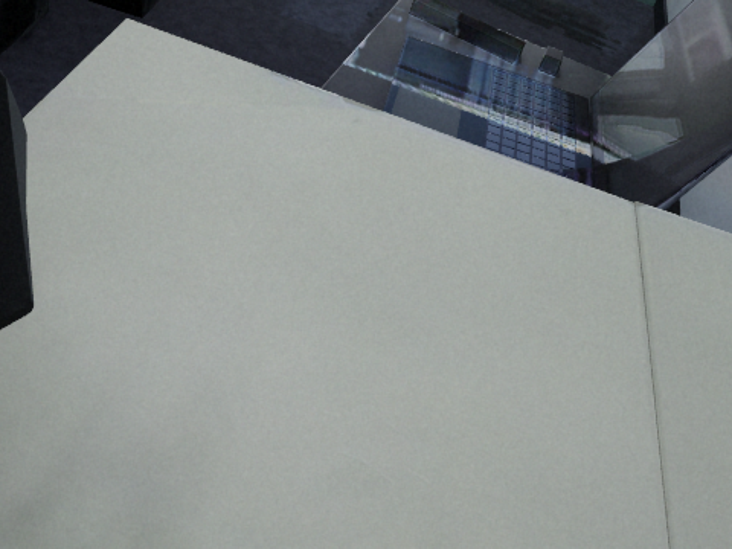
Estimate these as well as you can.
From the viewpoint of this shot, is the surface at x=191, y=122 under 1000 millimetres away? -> Yes.
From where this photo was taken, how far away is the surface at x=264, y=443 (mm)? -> About 437 millimetres.
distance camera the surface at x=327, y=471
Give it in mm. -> About 434 millimetres.
